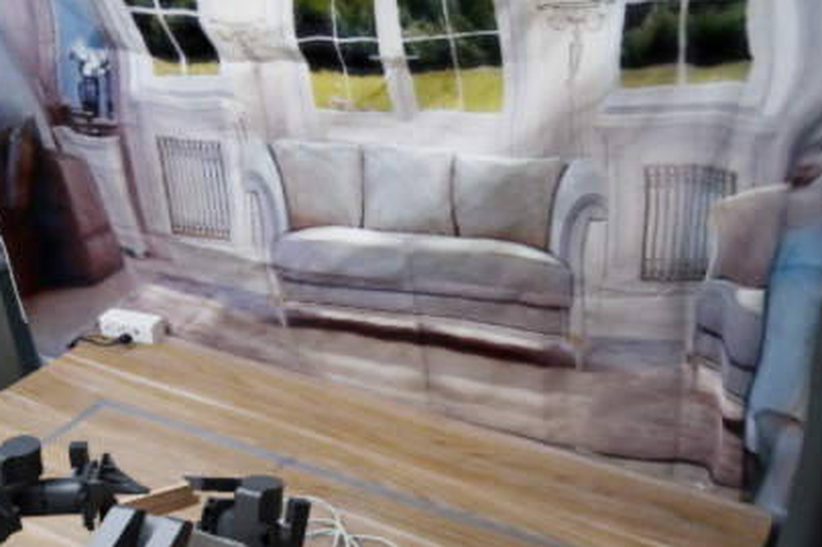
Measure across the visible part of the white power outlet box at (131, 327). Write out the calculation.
Real size ≈ 14.3 cm
Opposite edges: (102, 327), (164, 327)
Size in pixels = 164 − 102 = 62 px
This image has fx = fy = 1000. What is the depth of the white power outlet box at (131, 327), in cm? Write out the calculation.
Depth = focal length × real size ÷ size in pixels = 1000 × 14.3 ÷ 62 = 230.6 cm
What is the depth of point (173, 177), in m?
1.943
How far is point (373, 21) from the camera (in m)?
1.563
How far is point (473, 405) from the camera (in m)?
1.898
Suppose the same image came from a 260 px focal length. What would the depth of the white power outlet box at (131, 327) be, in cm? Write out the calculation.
Depth = focal length × real size ÷ size in pixels = 260 × 14.3 ÷ 62 = 60.0 cm
